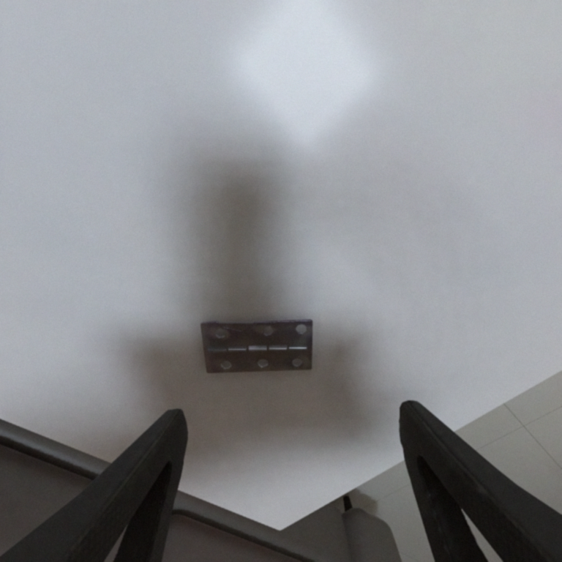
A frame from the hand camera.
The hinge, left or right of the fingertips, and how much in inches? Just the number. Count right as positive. -0.9
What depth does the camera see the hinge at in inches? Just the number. 5.3
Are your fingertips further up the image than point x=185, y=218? no
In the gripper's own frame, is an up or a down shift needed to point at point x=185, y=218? up
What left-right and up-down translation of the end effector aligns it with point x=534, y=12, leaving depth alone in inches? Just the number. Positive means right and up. (+3.0, +4.8)
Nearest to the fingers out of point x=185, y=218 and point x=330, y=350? point x=330, y=350
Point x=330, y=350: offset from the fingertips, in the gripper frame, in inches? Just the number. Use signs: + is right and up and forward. (+0.9, -0.5, +1.9)
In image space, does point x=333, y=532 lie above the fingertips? no
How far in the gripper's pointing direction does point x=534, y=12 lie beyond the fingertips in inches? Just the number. 2.0
